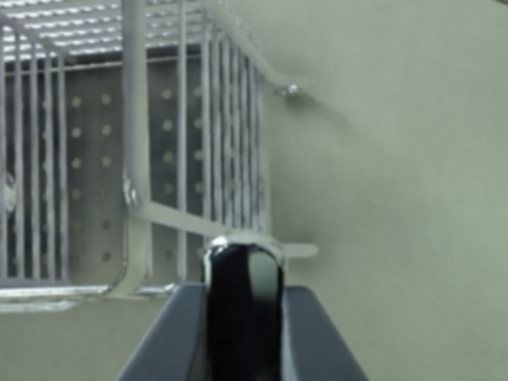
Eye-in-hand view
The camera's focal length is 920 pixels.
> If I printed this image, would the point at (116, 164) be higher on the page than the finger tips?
yes
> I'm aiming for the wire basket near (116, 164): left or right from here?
left
